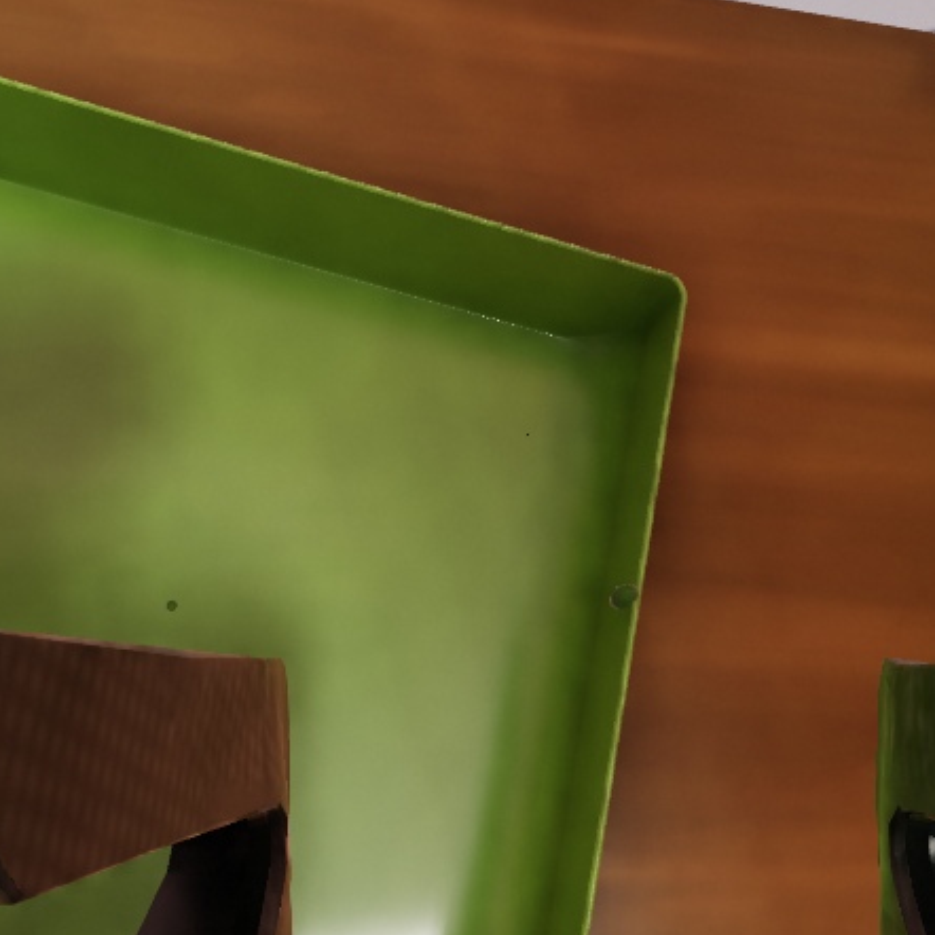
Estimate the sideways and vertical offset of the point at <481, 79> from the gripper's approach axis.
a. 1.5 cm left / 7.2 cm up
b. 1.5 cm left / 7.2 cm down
a. 1.5 cm left / 7.2 cm up
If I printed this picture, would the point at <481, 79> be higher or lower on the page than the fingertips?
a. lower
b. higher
b. higher
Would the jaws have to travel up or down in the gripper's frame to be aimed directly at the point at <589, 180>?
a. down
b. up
b. up
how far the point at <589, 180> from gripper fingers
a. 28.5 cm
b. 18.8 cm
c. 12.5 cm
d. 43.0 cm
a. 28.5 cm
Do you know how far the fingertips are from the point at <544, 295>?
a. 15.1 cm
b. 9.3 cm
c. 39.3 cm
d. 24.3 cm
d. 24.3 cm
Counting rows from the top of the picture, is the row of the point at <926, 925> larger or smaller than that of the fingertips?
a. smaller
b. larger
b. larger
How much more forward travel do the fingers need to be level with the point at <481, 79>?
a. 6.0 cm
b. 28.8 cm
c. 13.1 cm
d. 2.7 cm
b. 28.8 cm
